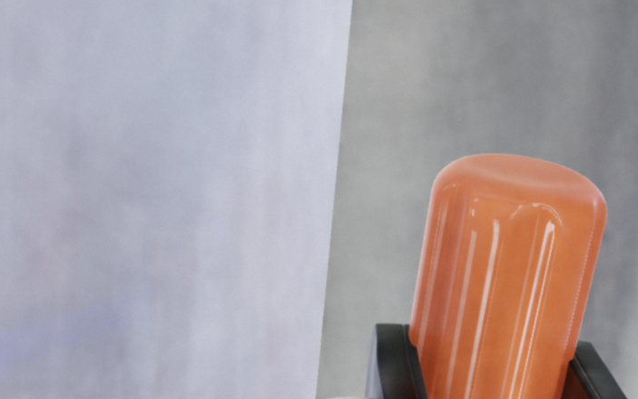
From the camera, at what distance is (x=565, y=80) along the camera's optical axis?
0.286 metres

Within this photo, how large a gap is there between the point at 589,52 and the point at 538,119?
2.6 cm

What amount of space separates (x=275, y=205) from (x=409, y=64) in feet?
0.471

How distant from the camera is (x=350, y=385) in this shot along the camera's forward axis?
0.321 metres

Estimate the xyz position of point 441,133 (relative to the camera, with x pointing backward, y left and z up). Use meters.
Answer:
(-0.303, -0.042, 0.023)

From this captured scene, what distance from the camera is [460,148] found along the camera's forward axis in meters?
0.301

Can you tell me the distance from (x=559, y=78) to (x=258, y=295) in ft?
0.507

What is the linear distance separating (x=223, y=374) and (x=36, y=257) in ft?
0.199

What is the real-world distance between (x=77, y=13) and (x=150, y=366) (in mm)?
59

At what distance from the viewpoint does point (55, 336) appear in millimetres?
120

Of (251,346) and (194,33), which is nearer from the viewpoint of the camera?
(194,33)

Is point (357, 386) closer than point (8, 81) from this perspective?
No

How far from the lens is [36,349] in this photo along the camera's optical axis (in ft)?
0.382

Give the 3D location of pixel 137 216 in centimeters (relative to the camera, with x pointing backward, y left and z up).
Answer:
(-13.4, 2.8, -0.3)

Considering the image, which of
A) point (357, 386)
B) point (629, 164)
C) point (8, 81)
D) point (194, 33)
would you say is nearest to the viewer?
point (8, 81)

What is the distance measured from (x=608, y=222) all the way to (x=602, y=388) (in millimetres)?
146

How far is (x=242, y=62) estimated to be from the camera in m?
0.159

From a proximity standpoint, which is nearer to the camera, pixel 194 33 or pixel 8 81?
pixel 8 81

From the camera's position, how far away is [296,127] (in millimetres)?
183

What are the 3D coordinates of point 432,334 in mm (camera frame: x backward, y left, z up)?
(-152, -20, -24)

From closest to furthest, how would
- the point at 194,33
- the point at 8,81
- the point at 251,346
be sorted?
1. the point at 8,81
2. the point at 194,33
3. the point at 251,346

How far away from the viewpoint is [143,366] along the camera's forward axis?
141 mm

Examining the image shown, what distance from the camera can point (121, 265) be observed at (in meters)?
0.132
